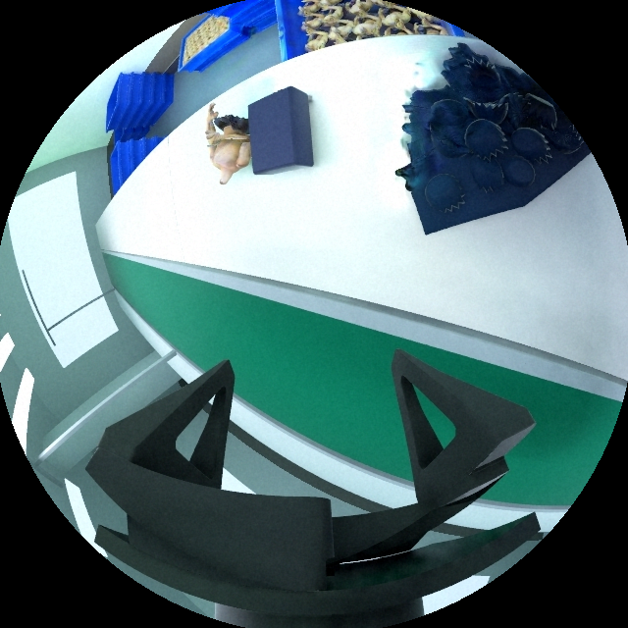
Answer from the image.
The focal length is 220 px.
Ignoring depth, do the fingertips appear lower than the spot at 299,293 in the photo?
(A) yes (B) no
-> (A)
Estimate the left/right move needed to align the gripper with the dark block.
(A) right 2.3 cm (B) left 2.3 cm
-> (B)
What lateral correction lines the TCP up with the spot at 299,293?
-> Left 1.5 cm
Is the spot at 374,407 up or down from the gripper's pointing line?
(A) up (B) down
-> (B)
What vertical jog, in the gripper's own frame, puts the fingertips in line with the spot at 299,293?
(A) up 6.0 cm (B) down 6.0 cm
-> (B)
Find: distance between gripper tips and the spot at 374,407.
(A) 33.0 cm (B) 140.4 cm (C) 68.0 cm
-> (A)
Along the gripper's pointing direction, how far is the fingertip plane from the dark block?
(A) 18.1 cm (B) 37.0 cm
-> (A)
